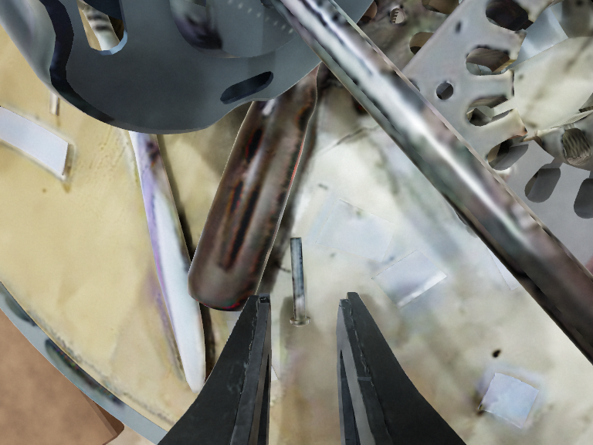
Looking at this photo, is the grey motor at x=165, y=91 or the screwdriver at x=267, y=174 farther from where the picture was taken? -> The screwdriver.
What's the depth of the dark grey bolt at x=296, y=242 in this frame in mm? -> 125 mm.
What's the distance to the white rectangular strip at x=30, y=137 from the camera position in mm? -> 136 mm.
What's the camera depth reading for the spot at x=425, y=289 in mm? -> 124 mm.
How far is the white rectangular strip at x=30, y=137 located from the grey motor at x=165, y=91 in mm? -> 90 mm.
i need the depth for the spot at x=293, y=164
(Unit: mm) -> 112 mm.
What's the range from the camera to the spot at x=8, y=140 in mm? -> 137 mm.
In this picture, how far from the camera is the spot at x=237, y=32 in mm? -> 68 mm.
